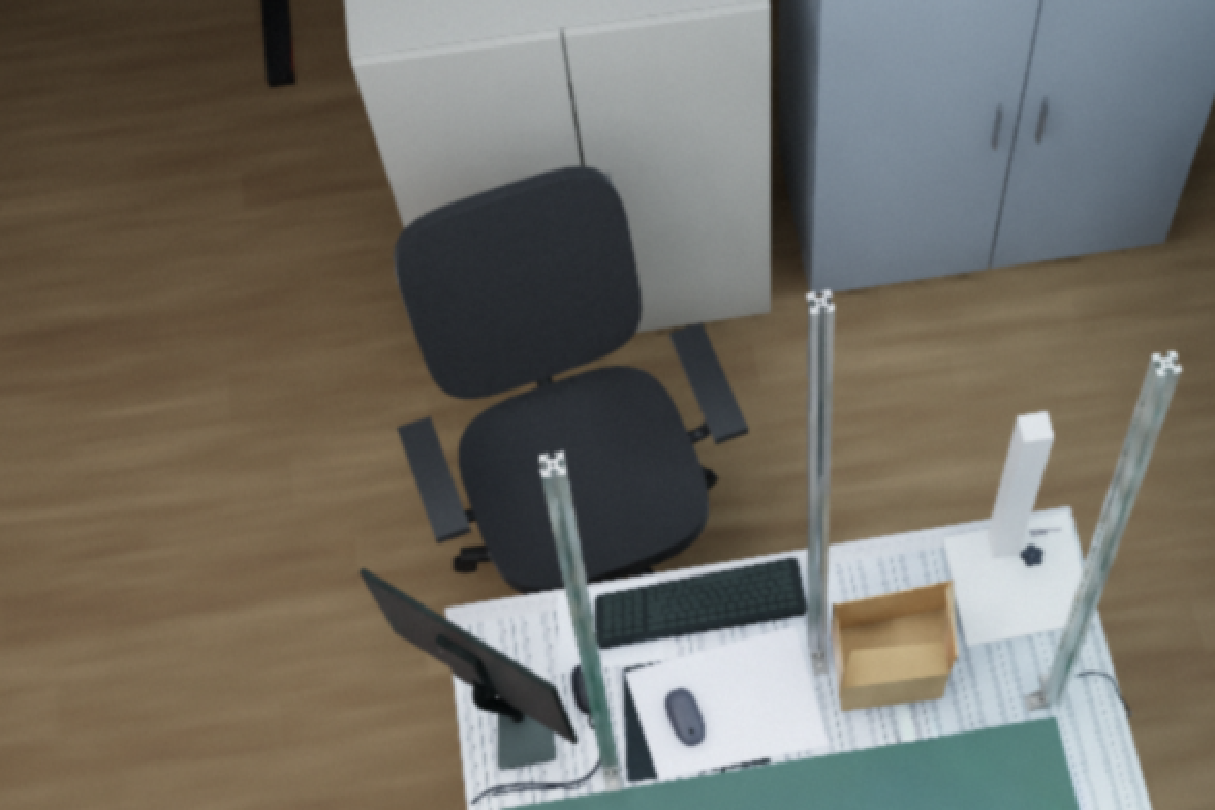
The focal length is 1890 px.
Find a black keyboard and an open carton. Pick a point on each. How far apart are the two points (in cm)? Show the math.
Black keyboard: at (676, 616), depth: about 351.2 cm
Open carton: at (918, 639), depth: about 350.8 cm
Gap across the image: about 45.0 cm
Depth gap = 351.2 - 350.8 = 0.4 cm
Straight-line distance = sqrt(gap across the image^2 + depth gap^2) = sqrt(45.0^2 + 0.4^2) = 45.0 cm
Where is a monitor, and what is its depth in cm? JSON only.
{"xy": [519, 730], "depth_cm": 342.7}
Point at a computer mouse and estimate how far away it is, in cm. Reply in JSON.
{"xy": [684, 726], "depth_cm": 341.1}
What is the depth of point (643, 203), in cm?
411.6
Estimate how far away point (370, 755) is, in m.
4.192
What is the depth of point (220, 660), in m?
4.291
